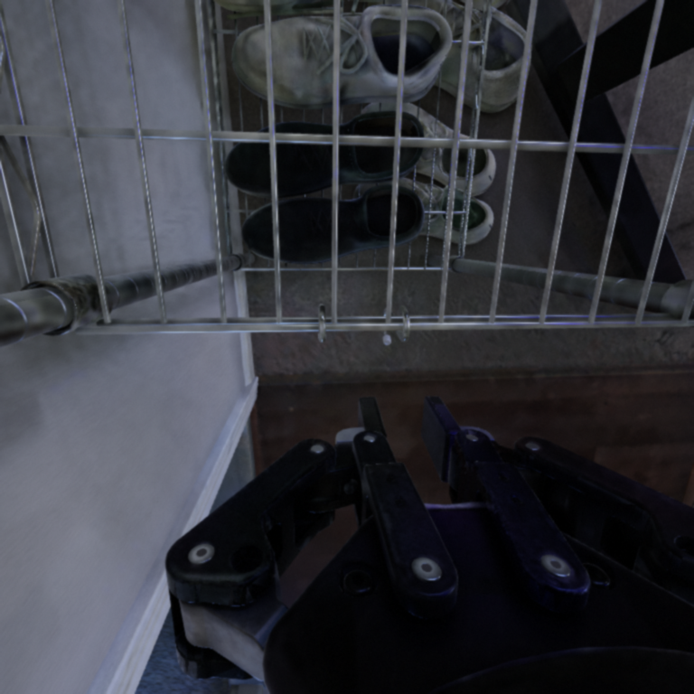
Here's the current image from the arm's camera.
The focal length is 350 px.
By how much should the gripper move forward to bring its tips level with the spot at [39, 213] in inches?
Answer:
1.9 inches
Compute the distance between the fingertips and the spot at [345, 150]. Report lengths in inches.
Answer:
16.9 inches
Please say if the spot at [153, 174] is on the left or right of the tool.
Answer:
left
Quick check: fingertips to the wire shoe rack seen at [57, 309], along the approach axis, how far in inches?
Answer:
0.8 inches
From the wrist camera's point of view, how high or low is the wire shoe rack seen at [57, 309] relative to the gripper's aim in inches?
Answer:
up: 2.0 inches
From the fingertips, how far forward (along the gripper axis) is the spot at [153, 174] in inches?
Answer:
10.0 inches
